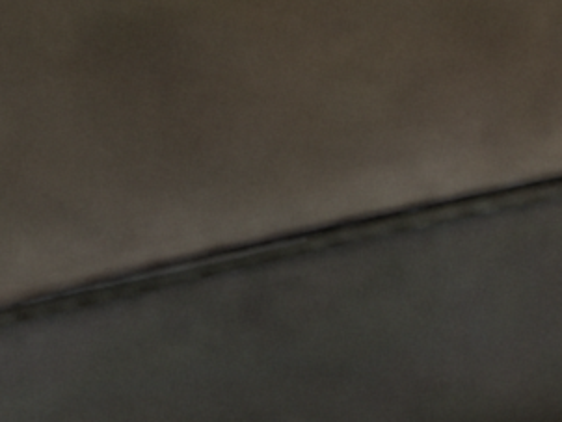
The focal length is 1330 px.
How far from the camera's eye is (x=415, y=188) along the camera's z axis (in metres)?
0.438

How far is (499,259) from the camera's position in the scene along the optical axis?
44.6 centimetres

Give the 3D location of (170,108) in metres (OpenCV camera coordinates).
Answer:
(-0.035, -0.032, 0.418)

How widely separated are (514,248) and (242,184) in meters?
0.092

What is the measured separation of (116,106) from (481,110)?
0.375 ft

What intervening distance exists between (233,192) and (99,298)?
65 mm

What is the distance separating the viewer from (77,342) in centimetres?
46.8

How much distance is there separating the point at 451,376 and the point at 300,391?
5.2 centimetres

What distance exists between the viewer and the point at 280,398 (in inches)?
18.40

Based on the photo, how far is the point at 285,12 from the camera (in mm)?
399

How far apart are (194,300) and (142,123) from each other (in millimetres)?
71

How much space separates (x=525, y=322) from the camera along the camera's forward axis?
0.453m

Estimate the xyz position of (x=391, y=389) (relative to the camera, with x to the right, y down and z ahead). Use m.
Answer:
(0.038, 0.062, 0.463)

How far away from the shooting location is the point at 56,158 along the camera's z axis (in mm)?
428

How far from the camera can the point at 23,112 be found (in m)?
0.416

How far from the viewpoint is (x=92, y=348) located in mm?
468

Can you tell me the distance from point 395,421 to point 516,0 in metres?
0.155

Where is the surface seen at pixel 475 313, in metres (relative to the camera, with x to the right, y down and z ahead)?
(0.066, 0.035, 0.453)
